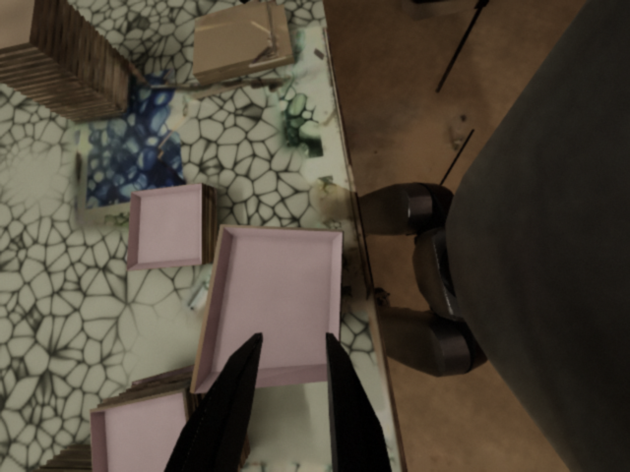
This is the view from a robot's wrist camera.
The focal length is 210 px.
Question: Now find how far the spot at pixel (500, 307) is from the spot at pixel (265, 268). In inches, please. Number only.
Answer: 5.7

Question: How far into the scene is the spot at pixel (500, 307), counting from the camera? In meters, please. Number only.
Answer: 0.101

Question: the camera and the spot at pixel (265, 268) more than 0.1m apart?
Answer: yep

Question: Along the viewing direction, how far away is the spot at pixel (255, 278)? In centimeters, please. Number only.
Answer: 16.5

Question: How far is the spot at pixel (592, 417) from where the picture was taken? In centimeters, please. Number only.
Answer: 5.5

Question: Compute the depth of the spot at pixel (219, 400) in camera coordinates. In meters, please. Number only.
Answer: 0.071

